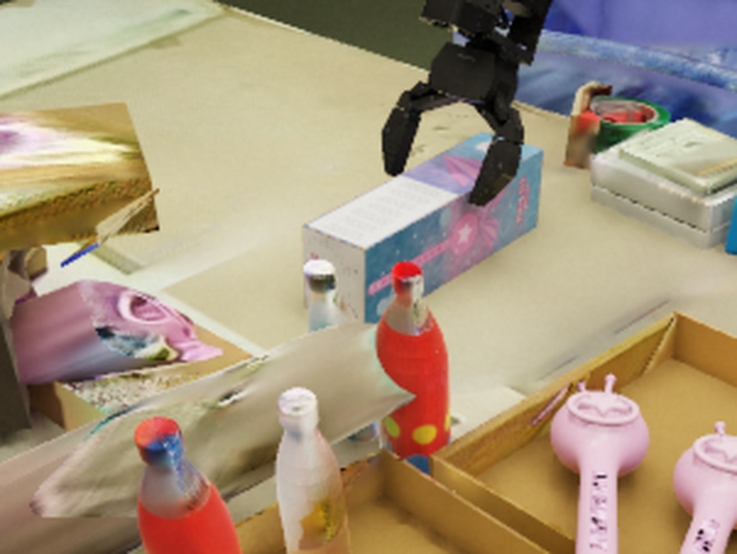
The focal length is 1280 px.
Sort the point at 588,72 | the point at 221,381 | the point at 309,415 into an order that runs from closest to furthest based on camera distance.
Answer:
1. the point at 309,415
2. the point at 221,381
3. the point at 588,72

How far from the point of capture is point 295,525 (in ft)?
3.121

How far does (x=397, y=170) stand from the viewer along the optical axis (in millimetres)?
1468

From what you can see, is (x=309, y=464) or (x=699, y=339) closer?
(x=309, y=464)

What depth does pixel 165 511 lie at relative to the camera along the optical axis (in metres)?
0.840

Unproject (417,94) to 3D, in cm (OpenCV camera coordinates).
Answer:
(5.3, -20.4, 145.4)

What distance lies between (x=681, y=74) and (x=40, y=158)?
94.2cm

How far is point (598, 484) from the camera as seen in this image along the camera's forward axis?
102.5 cm

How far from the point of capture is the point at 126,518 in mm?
956

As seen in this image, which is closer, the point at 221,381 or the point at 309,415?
the point at 309,415

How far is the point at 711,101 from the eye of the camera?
5.668ft

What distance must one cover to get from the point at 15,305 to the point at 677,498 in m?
0.626

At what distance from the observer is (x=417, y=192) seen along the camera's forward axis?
4.625 feet

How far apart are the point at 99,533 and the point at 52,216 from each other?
28.0 cm

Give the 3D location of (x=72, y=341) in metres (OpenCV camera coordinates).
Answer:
(-0.275, 0.060, 1.167)

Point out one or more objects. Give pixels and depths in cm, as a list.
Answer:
- pink plastic wand (601, 425): 109.3 cm

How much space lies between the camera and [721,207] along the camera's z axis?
149.3 cm

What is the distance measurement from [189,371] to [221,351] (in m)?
0.042
